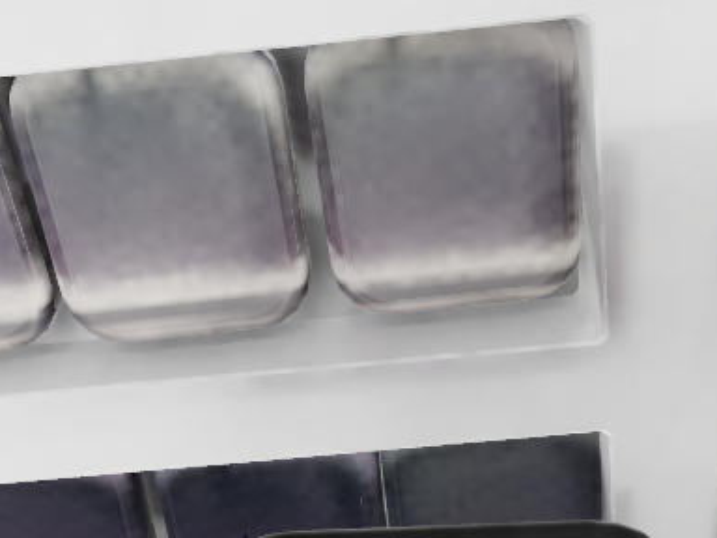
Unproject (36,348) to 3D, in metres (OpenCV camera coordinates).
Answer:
(-0.054, 0.013, 0.144)

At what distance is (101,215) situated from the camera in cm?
12.5

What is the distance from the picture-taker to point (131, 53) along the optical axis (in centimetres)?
11.0

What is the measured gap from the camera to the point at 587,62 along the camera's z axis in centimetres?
11.2

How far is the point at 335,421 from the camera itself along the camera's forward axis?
0.431ft

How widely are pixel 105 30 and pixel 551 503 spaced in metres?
0.103

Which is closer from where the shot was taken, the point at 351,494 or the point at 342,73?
the point at 342,73

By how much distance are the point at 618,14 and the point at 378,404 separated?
6.5 cm

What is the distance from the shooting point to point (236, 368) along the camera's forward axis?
5.11 inches

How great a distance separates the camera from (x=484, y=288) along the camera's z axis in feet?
0.423

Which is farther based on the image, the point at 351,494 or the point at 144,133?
the point at 351,494

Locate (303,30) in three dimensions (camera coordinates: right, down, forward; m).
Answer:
(-0.007, -0.030, 0.108)

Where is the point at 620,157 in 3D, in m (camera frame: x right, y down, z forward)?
(0.036, -0.015, 0.114)

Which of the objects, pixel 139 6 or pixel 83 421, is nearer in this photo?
pixel 139 6

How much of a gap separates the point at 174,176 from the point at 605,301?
6.5 cm

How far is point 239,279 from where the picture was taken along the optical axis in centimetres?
12.9

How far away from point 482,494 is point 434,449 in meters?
0.013

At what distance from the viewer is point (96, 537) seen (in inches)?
5.86

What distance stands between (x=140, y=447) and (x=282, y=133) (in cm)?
5.4

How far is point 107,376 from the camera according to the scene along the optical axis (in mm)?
132

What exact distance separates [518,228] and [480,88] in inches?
0.86
